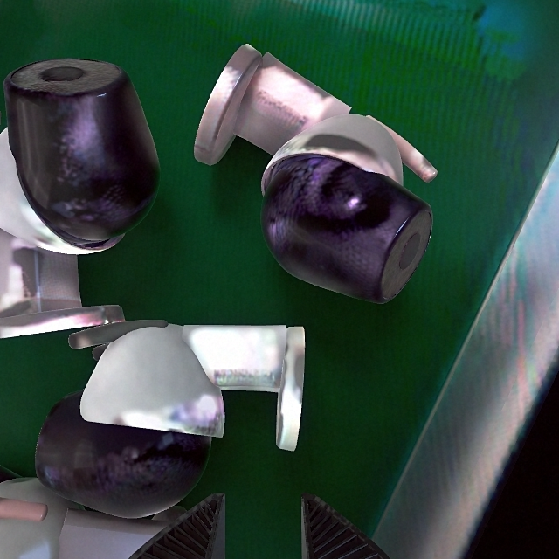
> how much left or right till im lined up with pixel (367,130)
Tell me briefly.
Best guess: 2.3 in right.
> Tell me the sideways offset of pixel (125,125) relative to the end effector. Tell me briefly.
Looks like 2.9 in left.
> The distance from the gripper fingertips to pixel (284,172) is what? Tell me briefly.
About 7.0 in from pixel (284,172).
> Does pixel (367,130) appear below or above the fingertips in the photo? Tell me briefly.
Pixel (367,130) appears above the fingertips in the photo.
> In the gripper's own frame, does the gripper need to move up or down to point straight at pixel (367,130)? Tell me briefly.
Move up.
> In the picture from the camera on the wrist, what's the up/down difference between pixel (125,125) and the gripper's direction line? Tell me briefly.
Pixel (125,125) is 6.1 in up.
